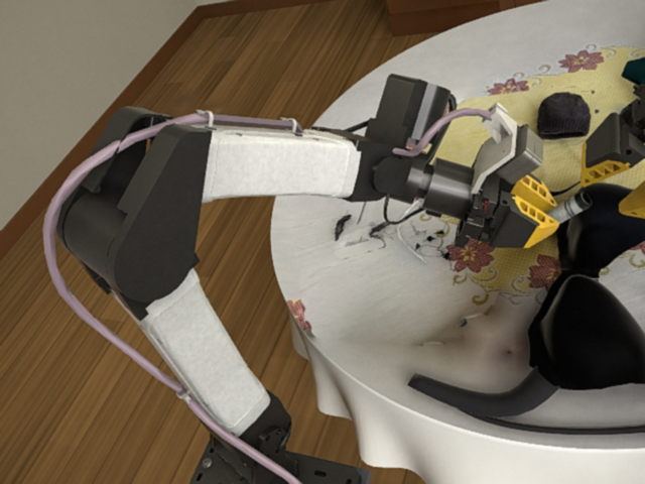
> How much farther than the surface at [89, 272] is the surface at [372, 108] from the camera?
The surface at [372, 108] sits 691 mm further back.
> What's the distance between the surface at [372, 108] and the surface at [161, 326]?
Around 786 mm.
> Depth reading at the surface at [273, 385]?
It's 1715 mm away.
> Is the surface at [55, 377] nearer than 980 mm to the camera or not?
No
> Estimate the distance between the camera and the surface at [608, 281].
749 mm, roughly.
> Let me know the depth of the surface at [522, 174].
Somewhere near 593 mm.
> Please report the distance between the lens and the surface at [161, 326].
It's roughly 474 mm from the lens.
